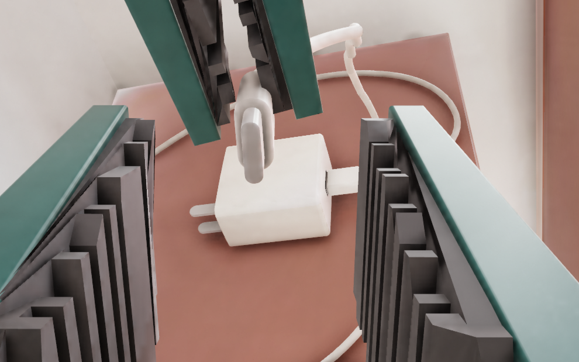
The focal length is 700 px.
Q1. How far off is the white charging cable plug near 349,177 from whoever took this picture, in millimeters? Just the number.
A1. 342

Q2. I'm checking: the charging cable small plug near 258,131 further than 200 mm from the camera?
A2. No.

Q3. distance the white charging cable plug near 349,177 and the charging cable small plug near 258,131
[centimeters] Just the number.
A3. 25.8

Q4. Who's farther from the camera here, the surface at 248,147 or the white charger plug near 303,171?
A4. white charger plug near 303,171

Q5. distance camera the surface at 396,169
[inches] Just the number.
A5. 2.5

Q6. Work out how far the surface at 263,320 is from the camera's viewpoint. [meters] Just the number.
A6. 0.315

